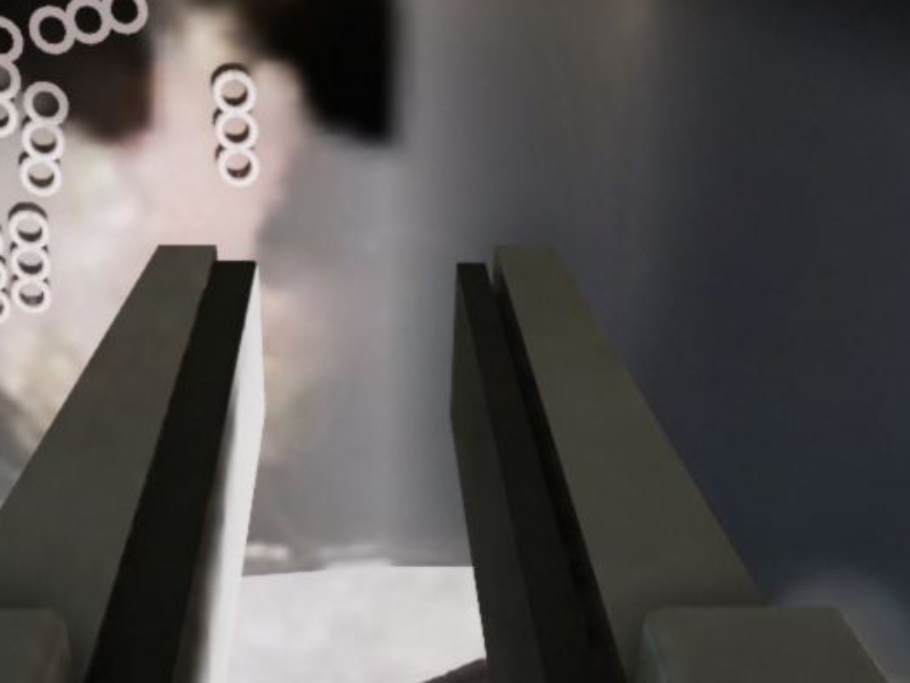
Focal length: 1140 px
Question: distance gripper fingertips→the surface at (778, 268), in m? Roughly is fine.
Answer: 0.04 meters.

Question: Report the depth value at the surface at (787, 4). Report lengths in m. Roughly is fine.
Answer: 0.09 meters.

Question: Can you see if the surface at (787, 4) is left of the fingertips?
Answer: No.

